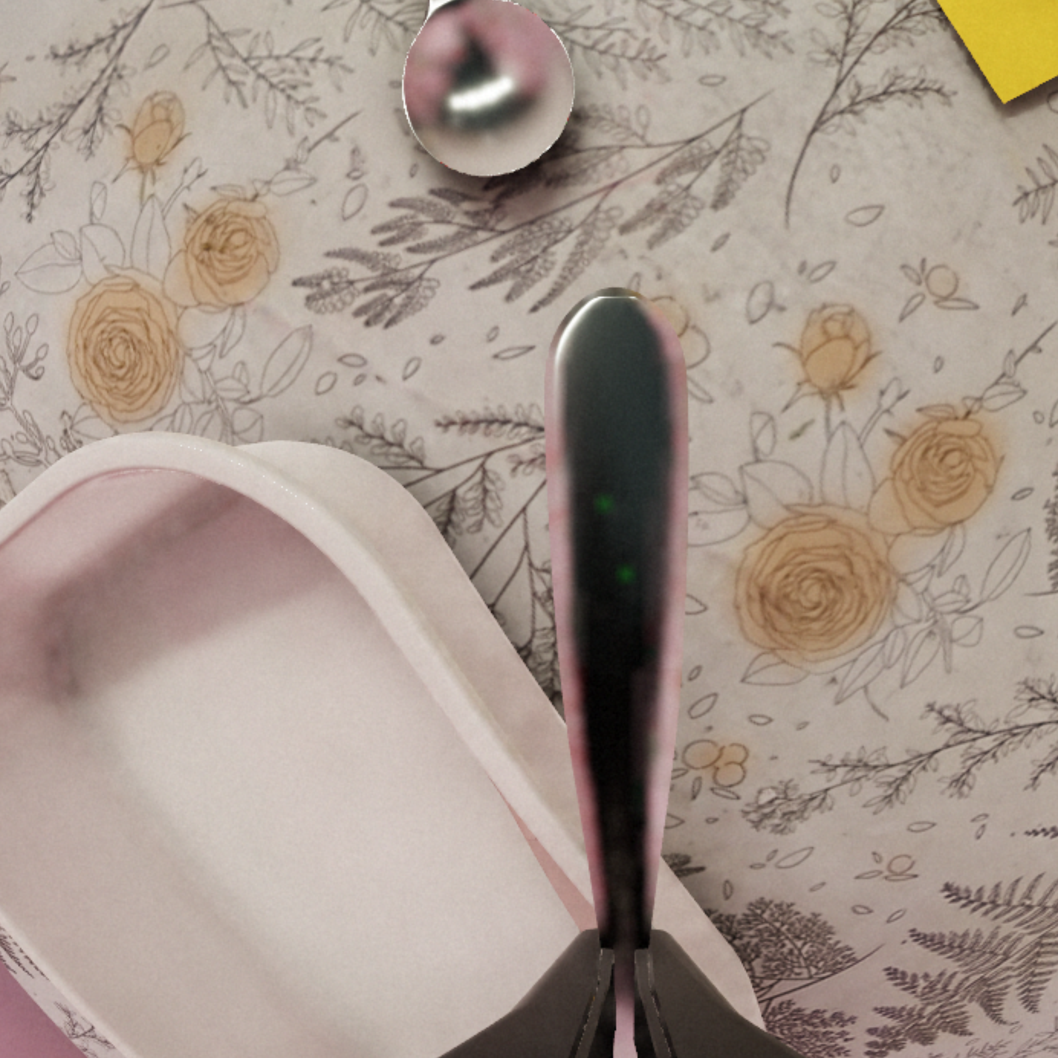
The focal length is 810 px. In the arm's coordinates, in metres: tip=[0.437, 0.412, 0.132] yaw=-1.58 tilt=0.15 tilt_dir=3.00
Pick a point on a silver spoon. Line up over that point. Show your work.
Silver spoon: pixel (470, 83)
Going straight down, the gripper lands at: (634, 658)
Offset right in the picture ≈ -0.037 m
Offset up in the picture ≈ 0.133 m
Picture right, in the arm's axes = (cos(yaw), sin(yaw)) = (cos(-1.58), sin(-1.58)) = (-0.009, -1.000)
Picture up, in the arm's axes = (-sin(yaw), cos(yaw)) = (1.000, -0.009)
Move = offset right × picture right + offset up × picture up = -0.037 × (-0.009, -1.000) + 0.133 × (1.000, -0.009) = (0.133, 0.036) m
Goal = tip + move = (0.437, 0.412) + (0.133, 0.036) = (0.570, 0.448) m
Distance to move = √(0.133² + 0.036²) = 0.138 m
Lined up before moving (within 0.02 m)? 0.138 ≥ 0.02, so no
